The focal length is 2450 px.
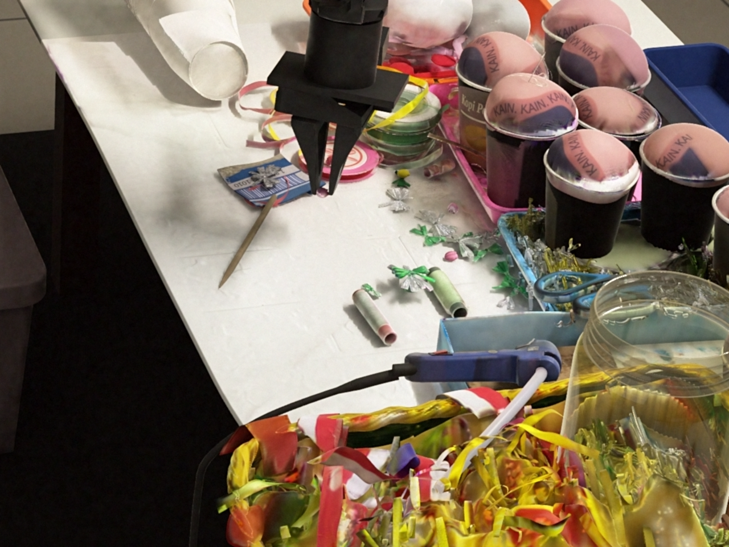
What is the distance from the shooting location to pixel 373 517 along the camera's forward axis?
5.196ft

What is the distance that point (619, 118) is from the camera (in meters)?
2.000

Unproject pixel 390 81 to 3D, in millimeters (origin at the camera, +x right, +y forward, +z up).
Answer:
(20, 1937, 152)

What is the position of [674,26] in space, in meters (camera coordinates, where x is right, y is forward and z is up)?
(0.418, 3.311, 0.333)

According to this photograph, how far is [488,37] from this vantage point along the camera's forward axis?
206.1cm

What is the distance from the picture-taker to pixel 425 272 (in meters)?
1.937

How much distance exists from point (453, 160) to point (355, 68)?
22.6 centimetres

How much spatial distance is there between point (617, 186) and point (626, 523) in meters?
0.401

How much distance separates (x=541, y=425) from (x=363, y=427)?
127 millimetres

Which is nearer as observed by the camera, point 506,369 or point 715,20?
point 506,369

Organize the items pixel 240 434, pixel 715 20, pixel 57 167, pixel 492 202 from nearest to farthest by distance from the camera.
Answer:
pixel 240 434 → pixel 492 202 → pixel 57 167 → pixel 715 20

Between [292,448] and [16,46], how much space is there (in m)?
1.543

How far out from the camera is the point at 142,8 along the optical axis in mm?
2224

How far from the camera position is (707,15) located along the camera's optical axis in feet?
10.989

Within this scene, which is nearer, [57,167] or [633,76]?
[633,76]

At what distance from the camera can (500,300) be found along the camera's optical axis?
193.0 centimetres

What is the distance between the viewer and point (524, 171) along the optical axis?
6.577 ft
